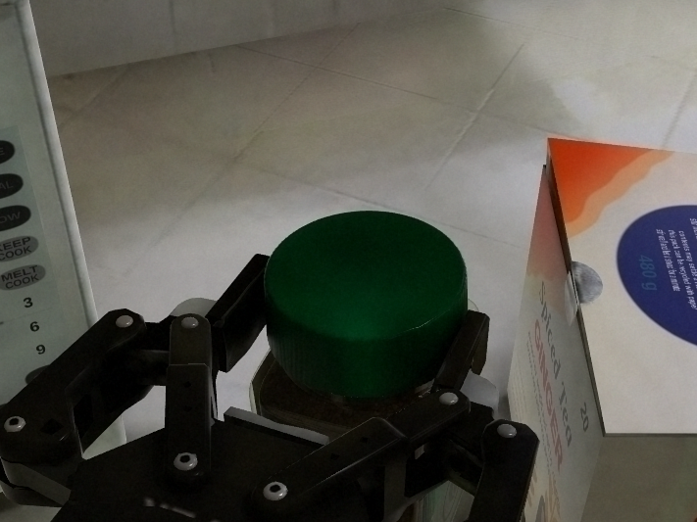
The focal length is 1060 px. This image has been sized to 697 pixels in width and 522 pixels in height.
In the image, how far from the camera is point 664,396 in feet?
1.009

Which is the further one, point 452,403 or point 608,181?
point 608,181

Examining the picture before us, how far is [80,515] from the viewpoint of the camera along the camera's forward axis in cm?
23.3

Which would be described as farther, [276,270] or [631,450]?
[276,270]

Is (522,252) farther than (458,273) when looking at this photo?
Yes

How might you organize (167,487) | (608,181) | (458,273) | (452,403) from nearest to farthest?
(167,487) → (452,403) → (458,273) → (608,181)

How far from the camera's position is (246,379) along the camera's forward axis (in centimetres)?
48.1

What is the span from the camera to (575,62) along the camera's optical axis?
0.690 metres

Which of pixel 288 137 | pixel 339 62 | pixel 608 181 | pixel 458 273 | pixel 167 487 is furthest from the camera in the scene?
pixel 339 62

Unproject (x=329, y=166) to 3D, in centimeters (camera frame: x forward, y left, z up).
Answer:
(60.4, 1.1, 5.4)

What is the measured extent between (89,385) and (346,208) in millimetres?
295

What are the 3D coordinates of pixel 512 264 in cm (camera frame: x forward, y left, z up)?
(54.2, -8.4, -0.2)

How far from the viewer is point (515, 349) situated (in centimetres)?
45.5

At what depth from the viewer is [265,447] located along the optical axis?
274 mm

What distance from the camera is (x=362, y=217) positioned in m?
0.347

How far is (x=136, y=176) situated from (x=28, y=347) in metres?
0.241

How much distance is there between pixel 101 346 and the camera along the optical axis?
0.301 meters

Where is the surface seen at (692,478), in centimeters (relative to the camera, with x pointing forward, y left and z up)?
(31.0, -10.2, -6.4)

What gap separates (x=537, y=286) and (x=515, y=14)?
382mm

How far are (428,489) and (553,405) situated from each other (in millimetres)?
94

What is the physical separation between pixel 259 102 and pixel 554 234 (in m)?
0.321

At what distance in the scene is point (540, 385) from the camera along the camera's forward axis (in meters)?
0.394

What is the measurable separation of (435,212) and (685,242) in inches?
9.04
